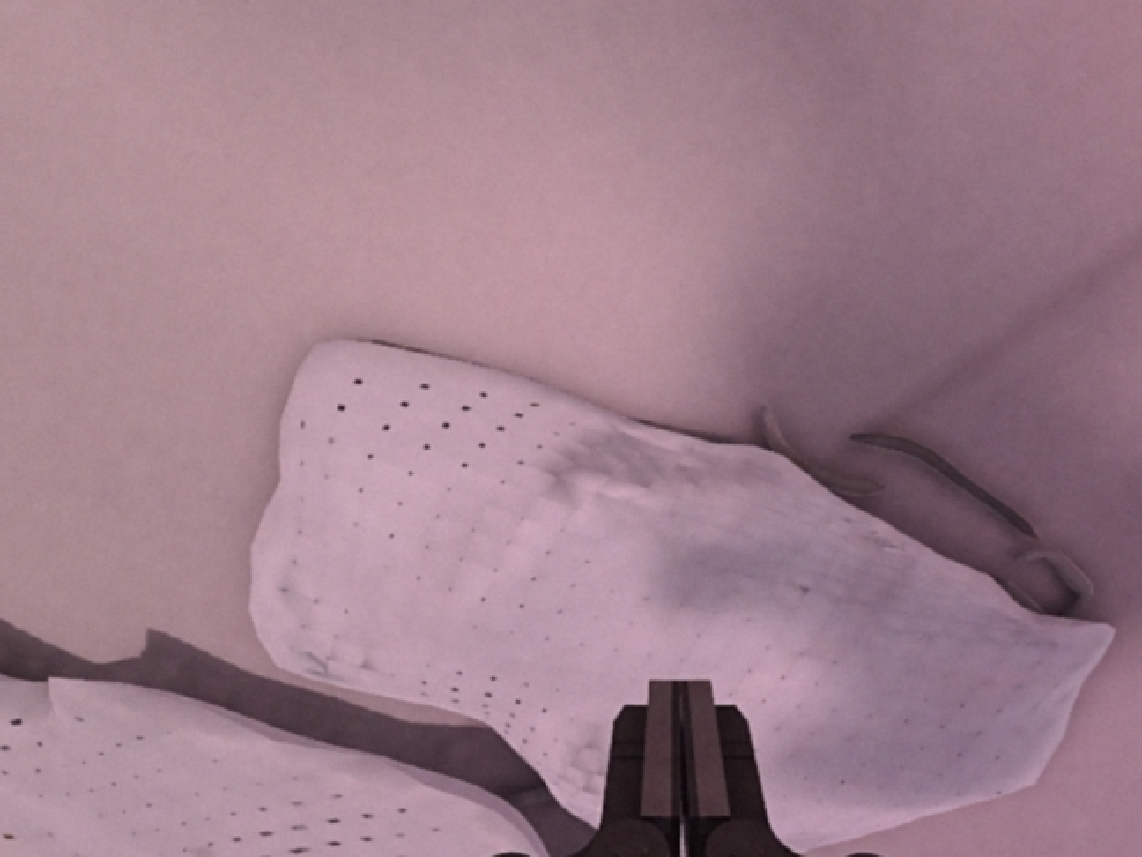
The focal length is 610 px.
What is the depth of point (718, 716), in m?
0.127
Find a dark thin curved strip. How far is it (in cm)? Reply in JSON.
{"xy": [880, 439], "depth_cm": 19.9}
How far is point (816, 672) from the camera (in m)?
0.205
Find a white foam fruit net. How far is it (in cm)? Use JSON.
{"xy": [786, 529], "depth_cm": 19.1}
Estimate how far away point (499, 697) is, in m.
0.214
